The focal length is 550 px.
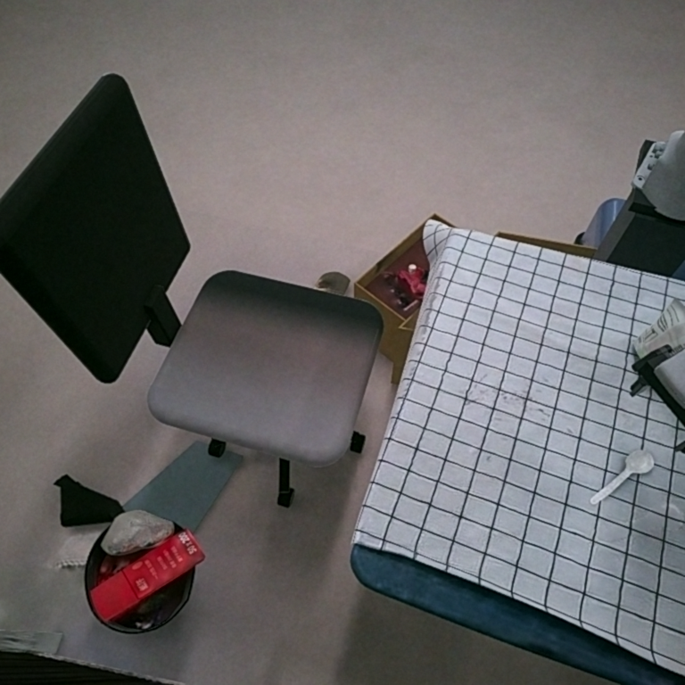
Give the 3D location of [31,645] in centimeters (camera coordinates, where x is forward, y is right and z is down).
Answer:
(124.0, -70.6, 68.8)

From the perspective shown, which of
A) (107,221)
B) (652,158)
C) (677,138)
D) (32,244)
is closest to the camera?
(32,244)

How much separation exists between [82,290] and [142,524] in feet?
1.77

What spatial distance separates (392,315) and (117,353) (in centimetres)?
74.2

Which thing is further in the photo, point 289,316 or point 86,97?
point 289,316

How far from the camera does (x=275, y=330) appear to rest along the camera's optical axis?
4.209 ft

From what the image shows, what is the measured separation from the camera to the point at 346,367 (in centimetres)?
123.0

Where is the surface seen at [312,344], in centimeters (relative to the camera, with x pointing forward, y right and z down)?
(126.1, -6.9, 0.5)

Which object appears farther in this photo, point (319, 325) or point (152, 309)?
point (319, 325)

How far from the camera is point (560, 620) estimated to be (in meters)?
0.76

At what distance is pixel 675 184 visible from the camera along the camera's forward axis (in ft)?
3.49

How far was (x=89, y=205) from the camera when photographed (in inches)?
36.27

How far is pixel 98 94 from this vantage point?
2.964 ft

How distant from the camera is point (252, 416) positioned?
117.3 centimetres

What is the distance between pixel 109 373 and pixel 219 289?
0.35 meters

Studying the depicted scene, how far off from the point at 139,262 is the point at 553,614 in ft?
3.14

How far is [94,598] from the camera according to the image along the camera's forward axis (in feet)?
3.82
